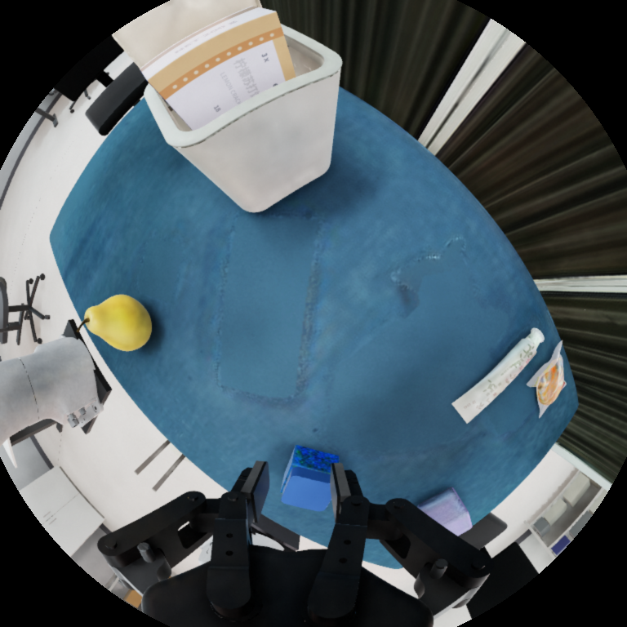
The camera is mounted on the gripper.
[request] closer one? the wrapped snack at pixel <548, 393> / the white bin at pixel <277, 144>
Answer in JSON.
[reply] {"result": "white bin"}
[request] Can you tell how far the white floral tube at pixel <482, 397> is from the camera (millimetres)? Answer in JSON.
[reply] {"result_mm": 266}
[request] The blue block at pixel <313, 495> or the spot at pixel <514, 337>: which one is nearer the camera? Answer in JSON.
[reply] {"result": "blue block at pixel <313, 495>"}
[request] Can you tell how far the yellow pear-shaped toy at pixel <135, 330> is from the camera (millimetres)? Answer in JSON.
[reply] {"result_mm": 240}
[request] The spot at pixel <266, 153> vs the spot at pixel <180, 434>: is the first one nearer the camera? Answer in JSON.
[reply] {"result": true}
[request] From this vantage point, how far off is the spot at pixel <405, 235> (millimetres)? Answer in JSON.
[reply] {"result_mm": 267}
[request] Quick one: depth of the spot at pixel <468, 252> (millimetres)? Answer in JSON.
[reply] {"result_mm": 264}
